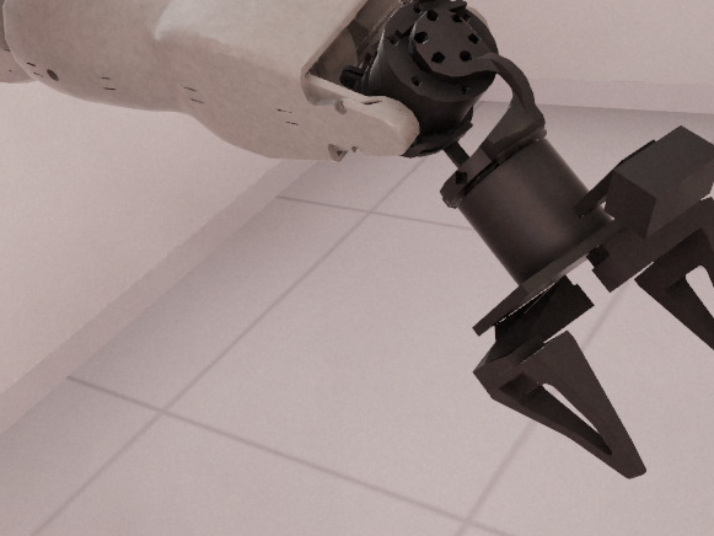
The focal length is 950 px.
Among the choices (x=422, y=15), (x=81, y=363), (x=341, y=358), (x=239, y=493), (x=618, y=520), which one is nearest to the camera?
(x=422, y=15)

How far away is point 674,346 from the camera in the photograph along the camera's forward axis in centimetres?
167.5

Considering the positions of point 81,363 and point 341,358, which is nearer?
point 341,358

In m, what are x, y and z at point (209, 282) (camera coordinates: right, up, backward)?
(-0.340, -0.032, -2.163)

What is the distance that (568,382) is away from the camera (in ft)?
1.397

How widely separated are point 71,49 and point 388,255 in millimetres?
1533

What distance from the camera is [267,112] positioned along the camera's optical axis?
1.728 ft

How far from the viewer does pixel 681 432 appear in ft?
4.944

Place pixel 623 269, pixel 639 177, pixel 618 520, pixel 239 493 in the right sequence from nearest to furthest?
1. pixel 639 177
2. pixel 623 269
3. pixel 618 520
4. pixel 239 493

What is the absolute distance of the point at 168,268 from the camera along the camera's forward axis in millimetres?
2164

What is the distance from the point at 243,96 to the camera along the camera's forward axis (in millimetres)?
527

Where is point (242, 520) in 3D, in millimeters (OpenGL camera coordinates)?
(-186, -410, -1529)

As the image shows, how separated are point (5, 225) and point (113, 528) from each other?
2.042 ft

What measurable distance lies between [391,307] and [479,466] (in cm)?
48.9

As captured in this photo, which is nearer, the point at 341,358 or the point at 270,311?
the point at 341,358

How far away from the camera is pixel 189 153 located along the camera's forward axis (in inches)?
85.55

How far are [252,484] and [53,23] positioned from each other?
3.680ft

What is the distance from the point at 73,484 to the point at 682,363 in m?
1.087

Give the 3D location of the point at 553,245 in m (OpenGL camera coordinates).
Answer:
(0.094, 0.011, -0.459)

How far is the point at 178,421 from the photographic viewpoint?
1770 mm

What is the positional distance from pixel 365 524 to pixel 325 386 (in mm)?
353

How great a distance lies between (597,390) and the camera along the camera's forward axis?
43.2cm

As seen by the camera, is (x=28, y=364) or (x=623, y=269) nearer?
(x=623, y=269)
